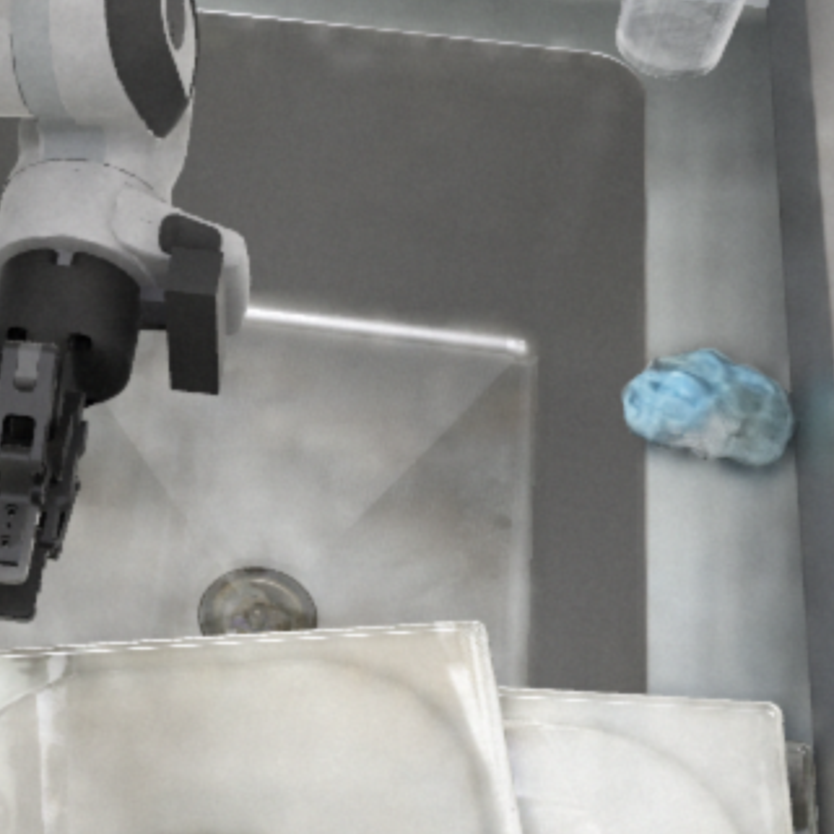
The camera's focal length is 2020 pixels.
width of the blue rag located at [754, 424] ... 87 millimetres
